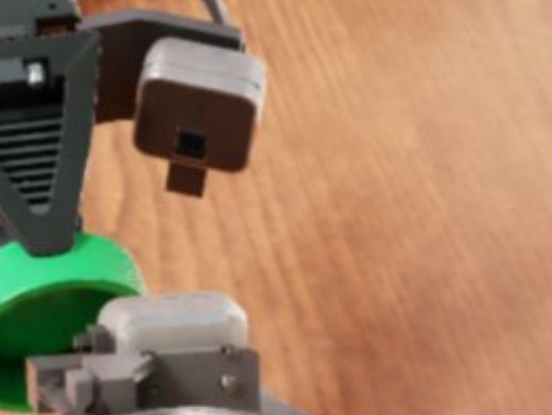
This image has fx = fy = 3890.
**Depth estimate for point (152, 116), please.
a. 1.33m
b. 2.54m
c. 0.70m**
a.

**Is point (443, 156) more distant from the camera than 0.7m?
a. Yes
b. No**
a.

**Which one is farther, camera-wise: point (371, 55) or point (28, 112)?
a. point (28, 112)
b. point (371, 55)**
b.

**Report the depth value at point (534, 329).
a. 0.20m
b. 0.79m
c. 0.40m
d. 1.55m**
d.

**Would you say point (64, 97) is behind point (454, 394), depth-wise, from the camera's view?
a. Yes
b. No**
b.

